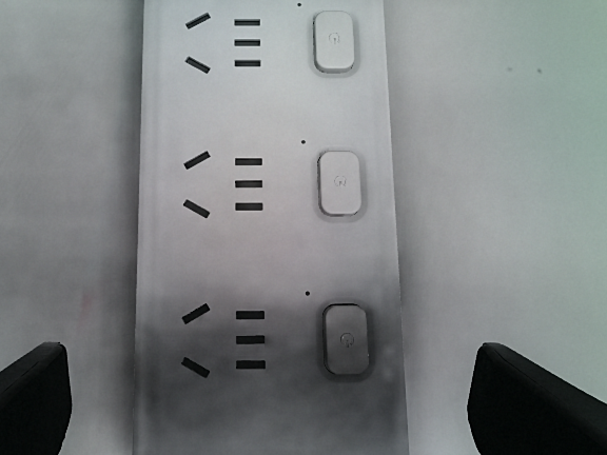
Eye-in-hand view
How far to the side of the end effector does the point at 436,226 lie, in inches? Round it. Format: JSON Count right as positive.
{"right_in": 2}
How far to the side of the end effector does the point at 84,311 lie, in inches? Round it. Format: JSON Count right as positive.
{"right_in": -2}
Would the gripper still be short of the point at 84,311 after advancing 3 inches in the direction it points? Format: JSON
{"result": false}
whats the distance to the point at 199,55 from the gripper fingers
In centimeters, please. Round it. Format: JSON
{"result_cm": 9}
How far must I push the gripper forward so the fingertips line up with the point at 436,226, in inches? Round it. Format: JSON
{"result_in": 2}
